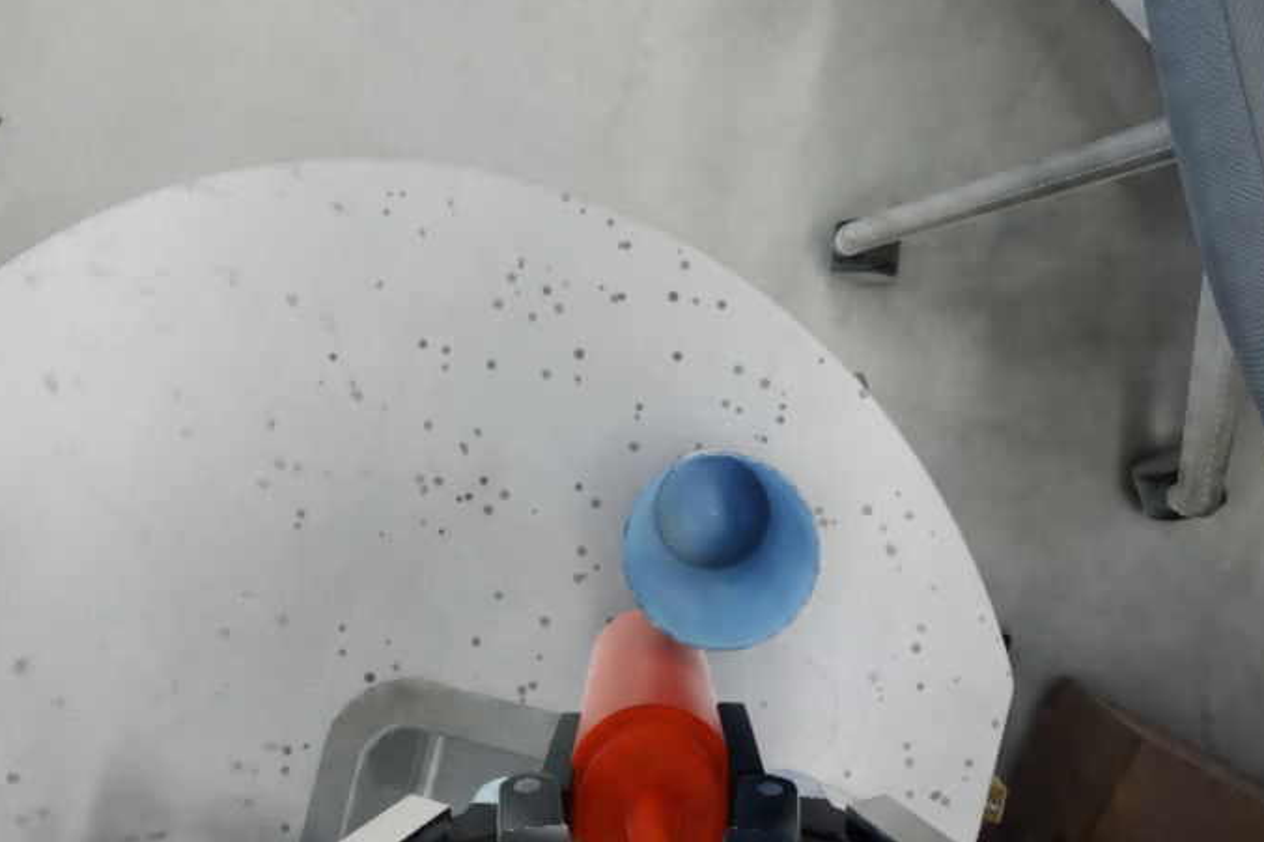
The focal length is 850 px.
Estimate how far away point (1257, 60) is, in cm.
37.4
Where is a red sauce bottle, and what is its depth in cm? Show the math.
Location: (661, 753)
Edge pixels: (575, 744), (725, 744)
Size in the image = 725 - 575 = 150 px
True size ~ 3.0 cm
Depth = focal length * true size / size in the image = 850 * 3.0 / 150 = 17.0 cm
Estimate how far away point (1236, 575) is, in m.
0.820
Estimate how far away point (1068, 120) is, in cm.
82.9
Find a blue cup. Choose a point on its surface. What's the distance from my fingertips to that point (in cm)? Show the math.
Where the fingertips would meet: at (652, 763), depth ~ 19.9 cm
Blue cup: at (710, 568), depth ~ 27.0 cm
Ahead = object depth - fingertip depth = 27.0 - 19.9 = 7.1 cm
Right of the fingertips ~ 1.7 cm
Down from the fingertips ~ -2.8 cm
Total distance = sqrt(ahead**2 + right**2 + down**2) = sqrt(7.1**2 + 1.7**2 + (-2.8)**2) = 7.8 cm
